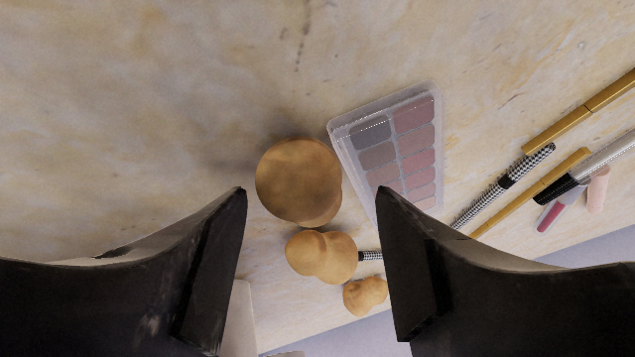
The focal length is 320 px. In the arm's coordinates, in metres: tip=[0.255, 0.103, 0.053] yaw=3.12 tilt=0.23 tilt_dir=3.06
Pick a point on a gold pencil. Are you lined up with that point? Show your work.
Gold pencil: pixel (615, 88)
Where the gripper would land: (300, 144)
Gap right in the image ~ 0.176 m
Gap up in the image ~ 0.007 m
Image right, in the arm's axes = (cos(yaw), sin(yaw)) = (cos(3.12), sin(3.12)) = (-1.000, 0.022)
Image up, in the arm's axes = (-sin(yaw), cos(yaw)) = (-0.022, -1.000)
Move = gap right * image right + gap up * image up = 0.176 * (-1.000, 0.022) + 0.007 * (-0.022, -1.000) = (-0.176, -0.003) m
New position = tip + move = (0.255, 0.103) + (-0.176, -0.003) = (0.079, 0.100) m
Distance to move = sqrt((-0.176)**2 + (-0.003)**2) = 0.176 m
Lined up (within 0.02 m)? 0.176 >= 0.02, so no
